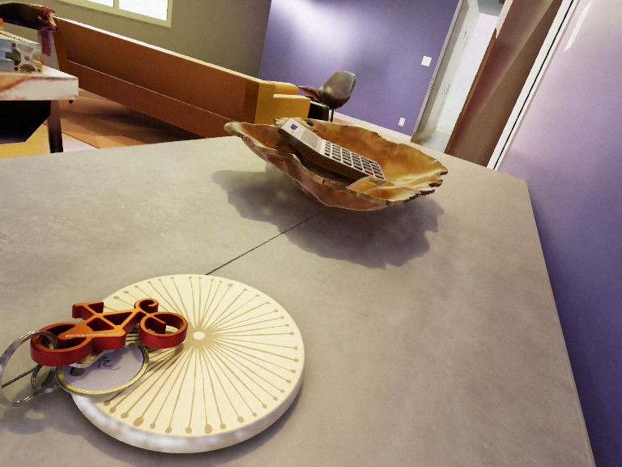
Q1. depth from camera for point (x=312, y=297)
Measure in mm. Answer in a sentence.
A1. The estimated depth of point (x=312, y=297) from the camera is 240 millimetres.

Q2. How far does the white round disc at (x=265, y=359) lie from the point of view of this shot? Measure in mm. Answer in a sentence.
A2. The camera sees the white round disc at (x=265, y=359) at a depth of 172 millimetres.

Q3. Is the calculator at (x=297, y=134) farther from the camera than the red key chain at (x=101, y=343), or is it the other way around? Answer in a sentence.
A3. Depth comparison of the calculator at (x=297, y=134) and the red key chain at (x=101, y=343): the farther is the calculator.

Q4. point (x=609, y=92) vs point (x=318, y=444), which is further away
Answer in a sentence.
A4. Measured from the camera, the farther of point (x=609, y=92) and point (x=318, y=444) is point (x=609, y=92).

Q5. Point (x=17, y=73): less than 360 millimetres from camera? True or false?
A5. False.

Q6. Please tell me the depth of point (x=555, y=194) as seen from the camera. Measure in mm. Answer in a sentence.
A6. From the look of it, point (x=555, y=194) is 563 millimetres from the camera.

Q7. Quick one: depth of point (x=27, y=49)? Measure in mm. Use a full sentence.
A7. The distance between the camera and point (x=27, y=49) comes out to 484 millimetres.

Q8. How far back from the lens is point (x=490, y=239)? Measure in mm. Tell me briefly.
A8. Point (x=490, y=239) lies at roughly 432 millimetres from the camera.

